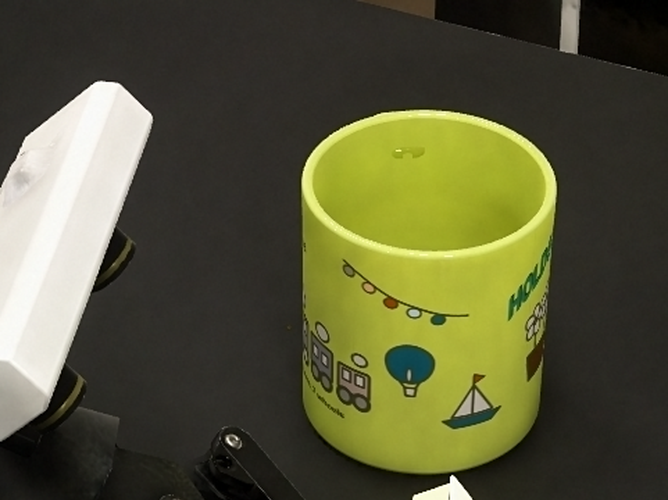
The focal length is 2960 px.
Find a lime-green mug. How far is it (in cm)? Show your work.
Location: (446, 353)
Edge pixels: (429, 110), (429, 474)
Apparent size = 474 - 110 = 364 px
Physical size ≈ 12.6 cm
Depth = focal length * physical size / apparent size = 2960 * 12.6 / 364 = 102.5 cm
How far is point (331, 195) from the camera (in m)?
1.02
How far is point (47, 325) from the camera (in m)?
0.77
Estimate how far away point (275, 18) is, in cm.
124.3
